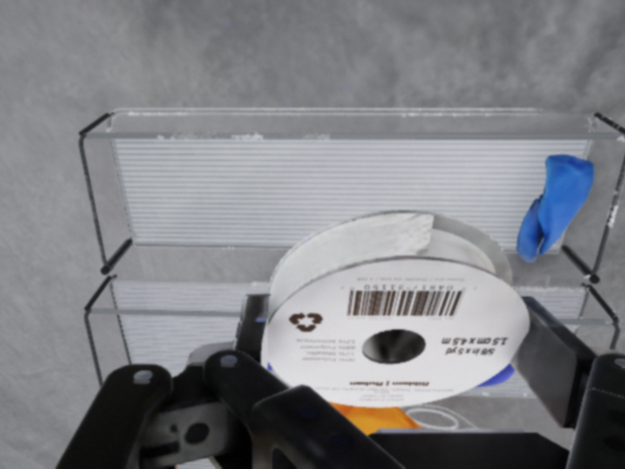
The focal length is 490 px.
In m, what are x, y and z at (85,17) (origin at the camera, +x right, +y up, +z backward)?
(-0.109, 0.104, -0.230)

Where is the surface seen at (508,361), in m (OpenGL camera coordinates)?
(0.064, -0.042, -0.161)

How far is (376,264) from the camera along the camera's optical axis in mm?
126

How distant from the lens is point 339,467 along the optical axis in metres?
0.08

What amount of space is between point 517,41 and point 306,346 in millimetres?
178

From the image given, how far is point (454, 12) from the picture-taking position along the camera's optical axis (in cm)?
22.4

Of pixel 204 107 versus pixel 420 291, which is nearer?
pixel 420 291

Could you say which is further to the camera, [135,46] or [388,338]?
[135,46]

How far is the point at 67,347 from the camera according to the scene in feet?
1.10

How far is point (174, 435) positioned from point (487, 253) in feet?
0.34

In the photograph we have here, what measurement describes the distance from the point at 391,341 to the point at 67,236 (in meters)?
0.22

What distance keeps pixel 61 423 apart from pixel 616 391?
0.39 metres

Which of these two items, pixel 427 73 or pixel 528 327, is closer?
pixel 528 327

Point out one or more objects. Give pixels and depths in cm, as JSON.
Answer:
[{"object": "white spool", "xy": [392, 333], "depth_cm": 16.9}]

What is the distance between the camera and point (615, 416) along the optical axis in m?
0.09

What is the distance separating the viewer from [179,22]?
0.756 feet

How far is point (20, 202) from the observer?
0.922ft

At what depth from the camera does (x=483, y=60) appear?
0.766 ft
